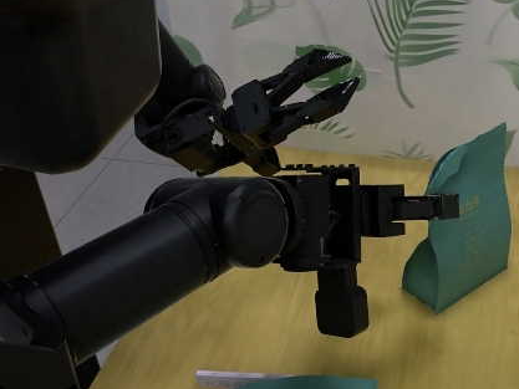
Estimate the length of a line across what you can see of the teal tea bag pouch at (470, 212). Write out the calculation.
Actual size ≈ 25.8 cm
Edges: (444, 310), (493, 128)
Apparent size = √((493 − 444)² + (310 − 128)²) = 188 px
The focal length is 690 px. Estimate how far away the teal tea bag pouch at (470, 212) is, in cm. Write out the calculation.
Depth = focal length × actual size / apparent size = 690 × 25.8 / 188 = 94.7 cm
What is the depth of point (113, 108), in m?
0.55
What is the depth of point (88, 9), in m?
0.48
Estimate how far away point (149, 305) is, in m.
0.51
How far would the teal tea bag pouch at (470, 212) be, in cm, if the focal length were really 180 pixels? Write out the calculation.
Depth = focal length × actual size / apparent size = 180 × 25.8 / 188 = 24.7 cm
